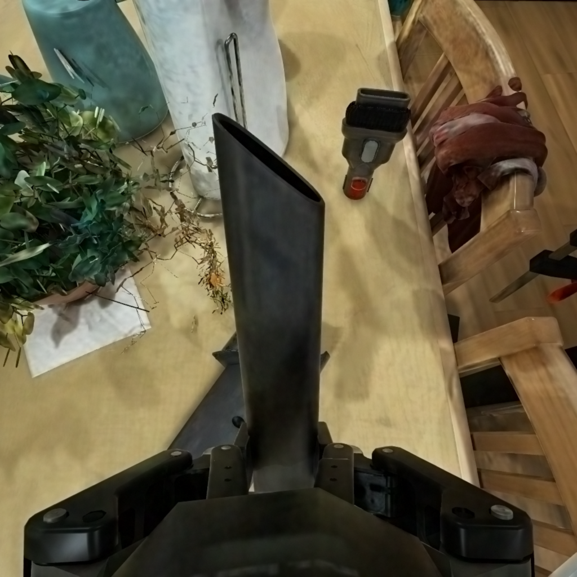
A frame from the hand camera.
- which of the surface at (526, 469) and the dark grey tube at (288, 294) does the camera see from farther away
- The surface at (526, 469).
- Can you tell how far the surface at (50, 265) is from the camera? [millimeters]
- 303 mm.
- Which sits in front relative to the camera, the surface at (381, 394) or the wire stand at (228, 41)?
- The wire stand at (228, 41).
